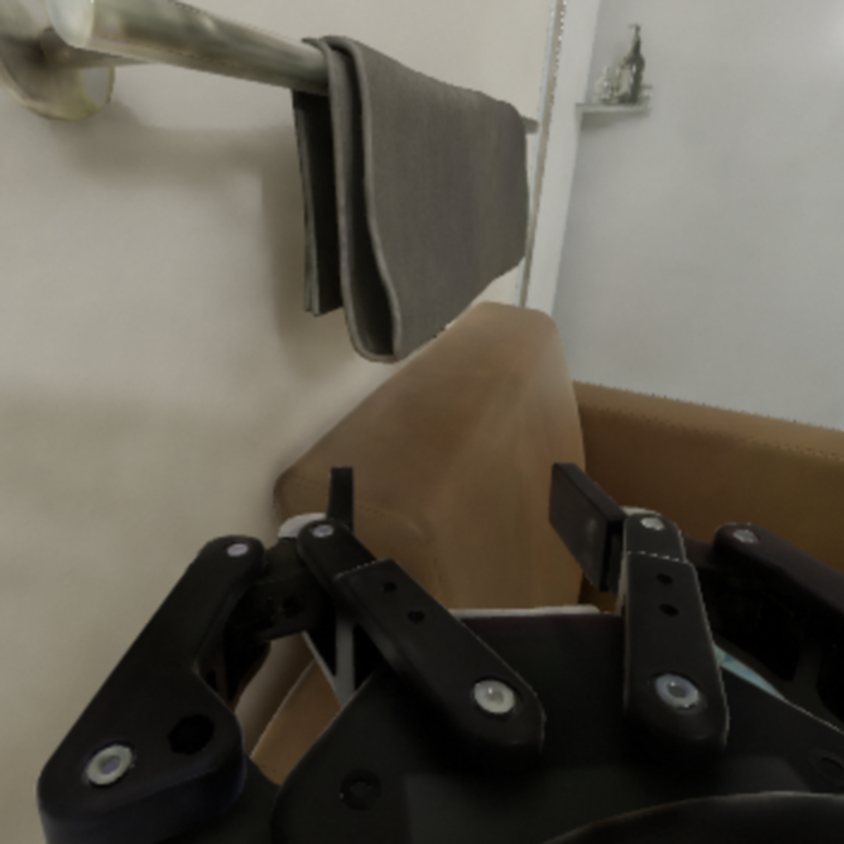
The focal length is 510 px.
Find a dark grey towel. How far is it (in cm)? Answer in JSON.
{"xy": [377, 205], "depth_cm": 25.6}
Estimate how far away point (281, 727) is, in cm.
37.3
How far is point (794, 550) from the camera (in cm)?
10.9
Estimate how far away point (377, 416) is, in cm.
46.5
